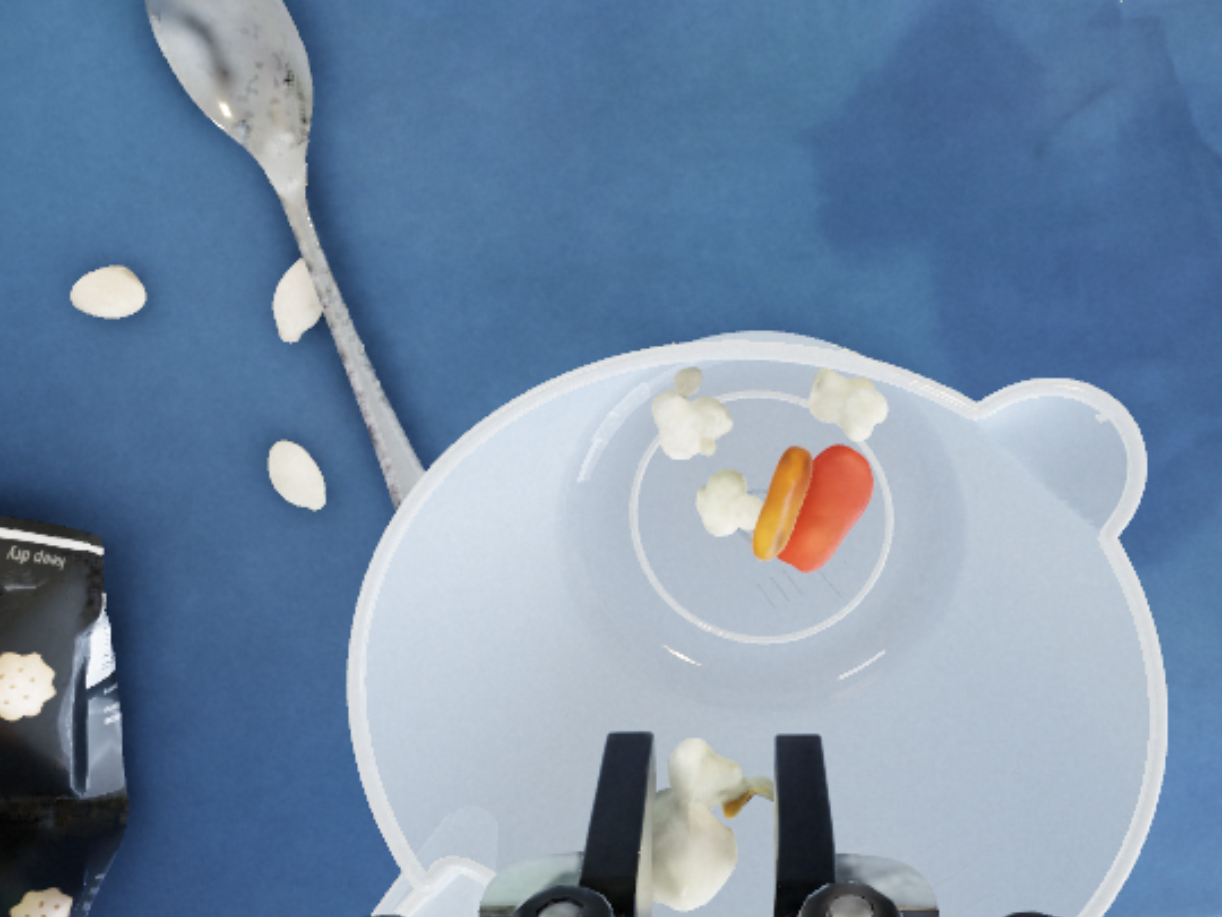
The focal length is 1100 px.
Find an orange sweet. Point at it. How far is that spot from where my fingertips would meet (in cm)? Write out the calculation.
Where the fingertips would meet: pixel (715, 790), depth ≈ 16.9 cm
Orange sweet: pixel (766, 528), depth ≈ 27.9 cm
Forward = object depth - fingertip depth = 27.9 - 16.9 = 11.0 cm
Right of the fingertips ≈ 1.0 cm
Down from the fingertips ≈ -2.7 cm
Distance = √(forward² + right² + down²) = √(11.0² + 1.0² + (-2.7)²) = 11.4 cm
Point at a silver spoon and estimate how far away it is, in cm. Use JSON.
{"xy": [268, 73], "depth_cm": 27.6}
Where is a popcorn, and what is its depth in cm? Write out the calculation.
Pixel: (702, 866)
Edges: (654, 806), (737, 853)
Size in the image = √((737 - 654)² + (853 - 806)²) = 95 px
Actual size ≈ 1.4 cm
Distance = focal length × actual size / size in the image = 1100 × 1.4 / 95 = 16.2 cm
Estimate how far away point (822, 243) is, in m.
0.284
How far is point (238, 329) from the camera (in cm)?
28.9
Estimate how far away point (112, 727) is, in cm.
30.5
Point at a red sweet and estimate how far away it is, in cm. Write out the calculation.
Pixel: (827, 521)
Edges: (806, 572), (853, 448)
Size in the image = √((853 - 806)² + (572 - 448)²) = 133 px
Actual size ≈ 3.6 cm
Distance = focal length × actual size / size in the image = 1100 × 3.6 / 133 = 29.8 cm
